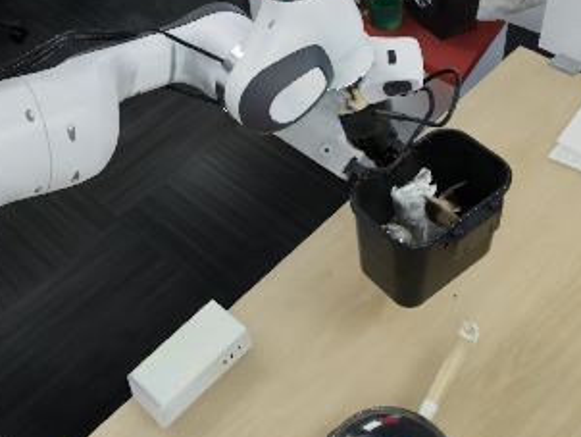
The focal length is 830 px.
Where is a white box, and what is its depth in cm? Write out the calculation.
Pixel: (189, 372)
Edge pixels: (142, 405), (236, 320)
Span in the image = √((236 − 142)² + (405 − 320)²) = 127 px
True span ≈ 18.1 cm
Distance = focal length × true span / span in the image = 830 × 18.1 / 127 = 118.3 cm
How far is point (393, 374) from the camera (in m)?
1.195
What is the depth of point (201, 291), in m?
2.254
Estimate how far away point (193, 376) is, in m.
1.178
